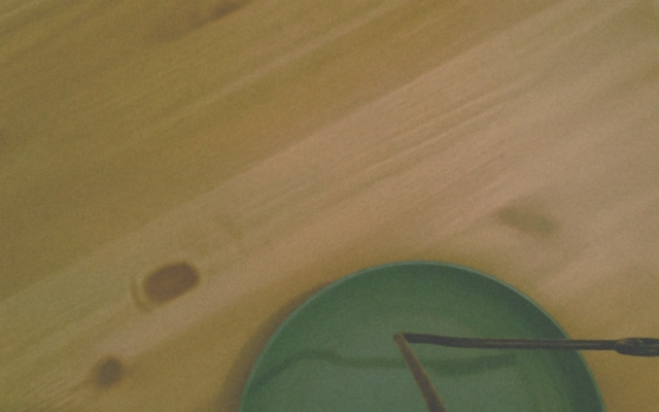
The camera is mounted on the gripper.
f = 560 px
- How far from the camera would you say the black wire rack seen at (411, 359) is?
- 7.6 inches.
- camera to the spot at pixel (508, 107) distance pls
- 13.5 inches.
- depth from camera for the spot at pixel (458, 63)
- 13.7 inches.
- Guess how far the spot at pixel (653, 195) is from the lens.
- 13.3 inches.
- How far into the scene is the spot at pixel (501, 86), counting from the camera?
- 13.6 inches.
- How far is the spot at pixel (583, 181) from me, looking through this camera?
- 13.3 inches.
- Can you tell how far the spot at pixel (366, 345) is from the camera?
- 12.4 inches.
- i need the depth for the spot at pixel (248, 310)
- 12.6 inches.
